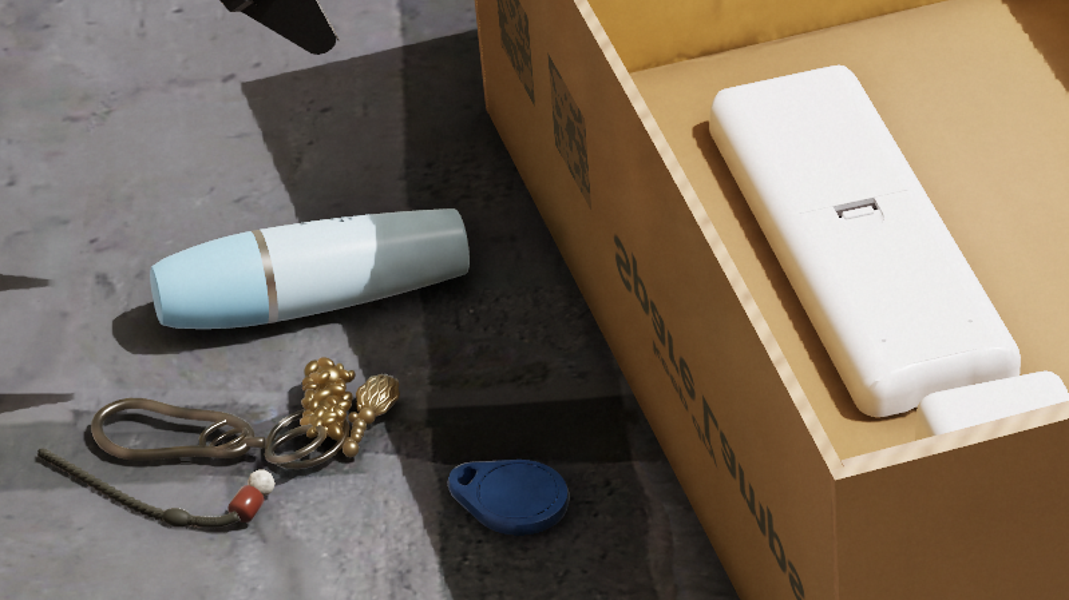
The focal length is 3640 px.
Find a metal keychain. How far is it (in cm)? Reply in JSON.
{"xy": [325, 388], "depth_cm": 99.2}
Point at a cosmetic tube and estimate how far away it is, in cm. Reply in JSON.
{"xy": [230, 282], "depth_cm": 101.0}
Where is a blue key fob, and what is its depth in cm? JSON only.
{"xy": [515, 508], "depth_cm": 95.8}
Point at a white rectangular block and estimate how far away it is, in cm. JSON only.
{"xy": [847, 225], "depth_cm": 101.8}
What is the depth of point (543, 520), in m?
0.95
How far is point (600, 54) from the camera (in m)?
0.93
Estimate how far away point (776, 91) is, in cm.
106.4
